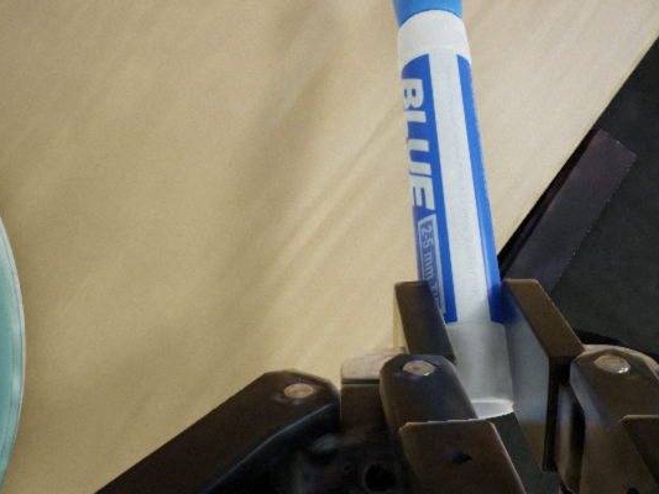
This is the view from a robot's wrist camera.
In this picture, how far from the camera is pixel 317,442 in cm? 11.8
Is pixel 80,136 at a shallower depth than pixel 646,448? Yes or no? no
Find the distance between pixel 646,82 and the camera. Give it in cm. 110.7
How far away does pixel 585,193 sit from the point where this was shot in cm? 103.7
How far into the scene is pixel 486,318, counting from the camera in cm? 16.5
Distance of pixel 514,64 relative to pixel 80,136 in cm? 13.1
Checking: how far is pixel 514,64 from my camera right now in cm? 25.7
What's the distance between pixel 317,442 and pixel 585,193 in cm? 97.5
